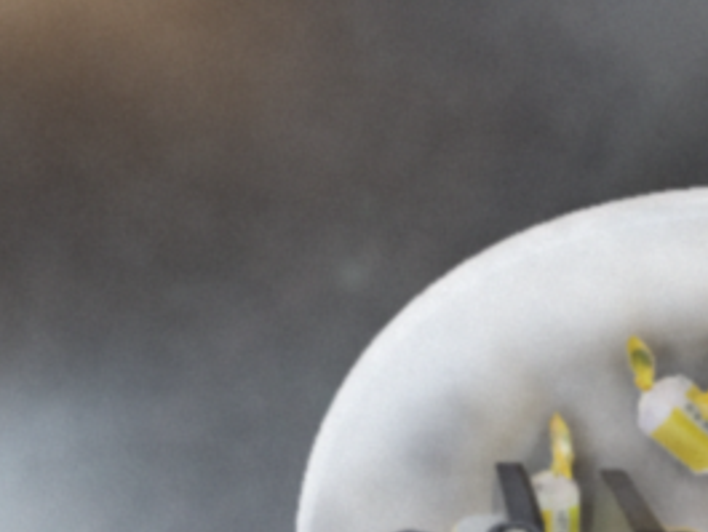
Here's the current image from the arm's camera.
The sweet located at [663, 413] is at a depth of one hundred thirty-one millimetres.
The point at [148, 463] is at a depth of two hundred eighty-five millimetres.
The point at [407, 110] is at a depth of one hundred ninety-six millimetres.
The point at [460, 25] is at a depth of one hundred eighty-four millimetres.
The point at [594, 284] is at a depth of one hundred nine millimetres.
